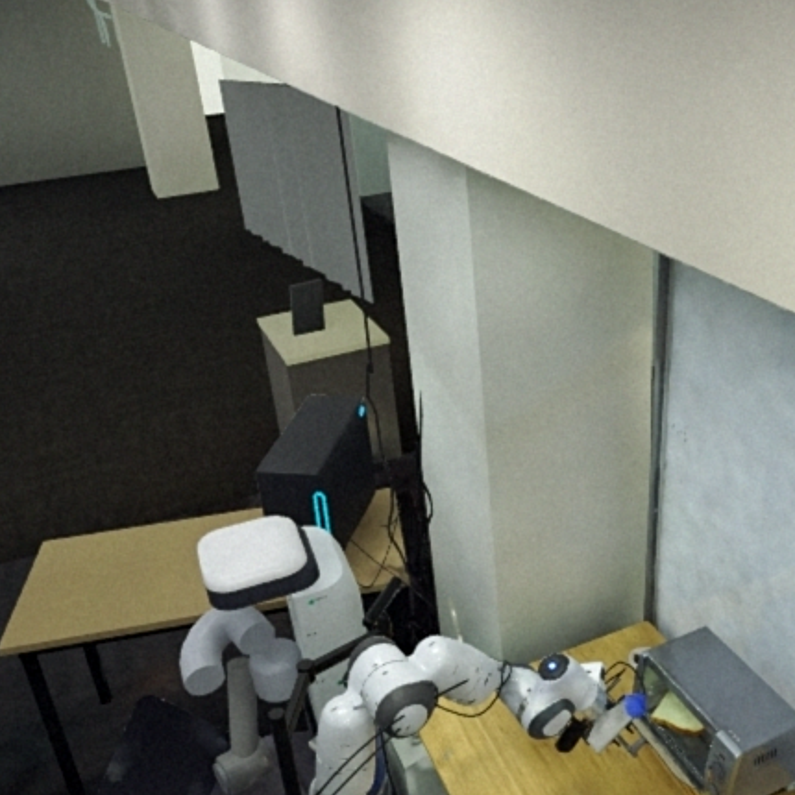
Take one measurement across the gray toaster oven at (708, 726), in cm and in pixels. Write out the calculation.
Actual size ≈ 42.8 cm
Edge pixels: (638, 660), (776, 791)
Size in pixels = √((776 - 638)² + (791 - 660)²) = 190 px
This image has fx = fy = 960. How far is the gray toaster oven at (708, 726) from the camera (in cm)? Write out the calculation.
Depth = focal length · actual size / size in pixels = 960 · 42.8 / 190 = 216.3 cm
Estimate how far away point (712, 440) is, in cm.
241.0
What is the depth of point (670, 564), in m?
2.737
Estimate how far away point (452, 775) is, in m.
2.375
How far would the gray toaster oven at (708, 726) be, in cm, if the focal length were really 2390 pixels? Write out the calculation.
Depth = focal length · actual size / size in pixels = 2390 · 42.8 / 190 = 538.4 cm
